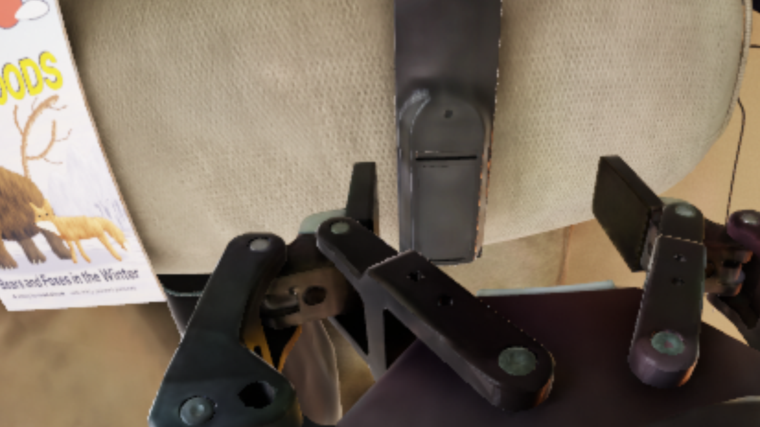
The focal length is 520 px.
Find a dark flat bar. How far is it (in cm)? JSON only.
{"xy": [446, 26], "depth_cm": 22.5}
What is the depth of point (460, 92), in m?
0.238
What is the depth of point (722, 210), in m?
1.292
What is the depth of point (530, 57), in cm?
25.3
